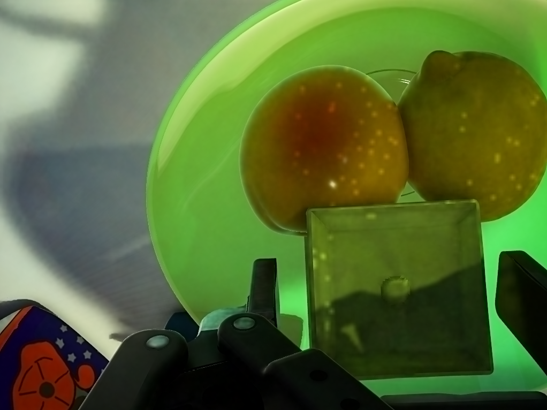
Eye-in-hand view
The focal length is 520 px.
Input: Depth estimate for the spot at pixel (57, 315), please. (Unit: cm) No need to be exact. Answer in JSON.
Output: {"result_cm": 30}
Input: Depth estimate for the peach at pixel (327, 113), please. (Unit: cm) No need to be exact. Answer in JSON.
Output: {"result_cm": 16}
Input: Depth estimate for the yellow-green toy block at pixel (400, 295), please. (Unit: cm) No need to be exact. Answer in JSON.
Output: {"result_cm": 16}
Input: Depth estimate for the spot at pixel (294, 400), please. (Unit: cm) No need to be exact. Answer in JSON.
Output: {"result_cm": 9}
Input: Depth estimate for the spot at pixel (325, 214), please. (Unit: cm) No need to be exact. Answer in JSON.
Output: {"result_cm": 16}
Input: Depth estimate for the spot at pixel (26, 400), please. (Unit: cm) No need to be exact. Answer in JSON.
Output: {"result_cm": 26}
